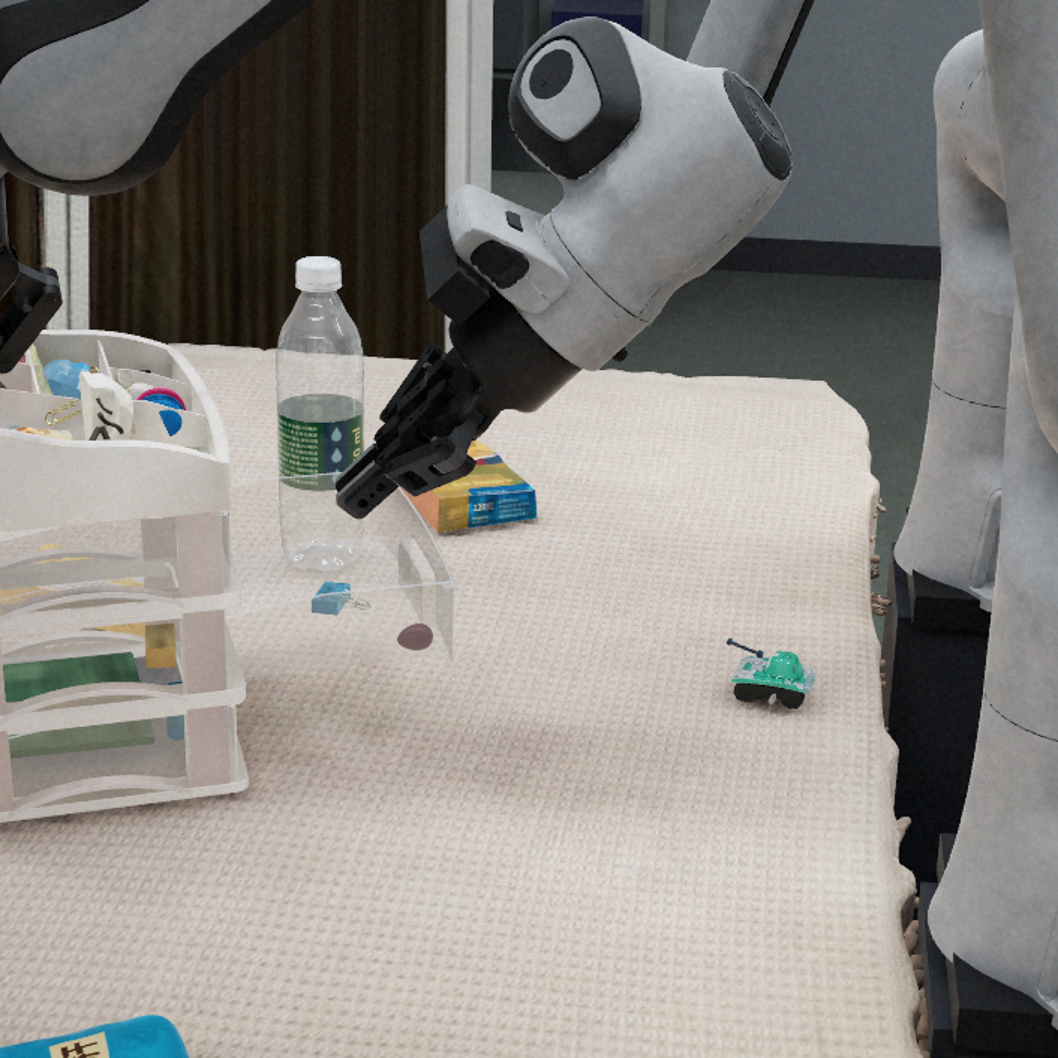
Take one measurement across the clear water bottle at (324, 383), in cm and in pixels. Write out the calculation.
Actual span ≈ 6.1 cm
Endpoints: (277, 383), (363, 383)
Span in pixels = 363 - 277 = 86 px
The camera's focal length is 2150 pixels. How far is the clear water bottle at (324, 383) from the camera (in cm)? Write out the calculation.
Depth = focal length * actual span / span in pixels = 2150 * 6.1 / 86 = 152.5 cm
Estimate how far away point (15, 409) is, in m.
1.24
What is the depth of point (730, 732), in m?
1.37
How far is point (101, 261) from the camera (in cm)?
201.4
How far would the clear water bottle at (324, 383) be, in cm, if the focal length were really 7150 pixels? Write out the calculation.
Depth = focal length * actual span / span in pixels = 7150 * 6.1 / 86 = 507.2 cm
